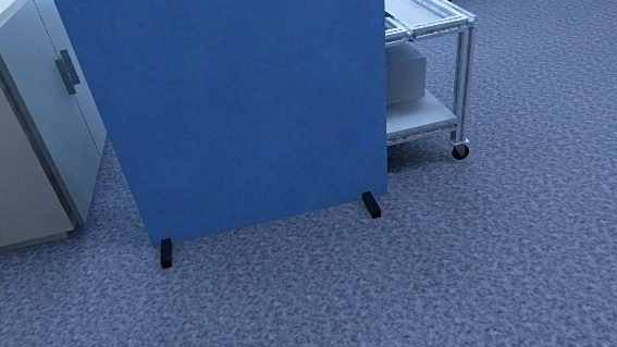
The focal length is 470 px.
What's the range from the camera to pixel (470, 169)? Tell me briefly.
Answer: 1.70 metres, roughly.
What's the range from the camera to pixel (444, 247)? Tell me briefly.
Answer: 1.41 metres, roughly.
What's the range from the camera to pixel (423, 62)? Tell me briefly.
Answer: 1.69 metres, roughly.
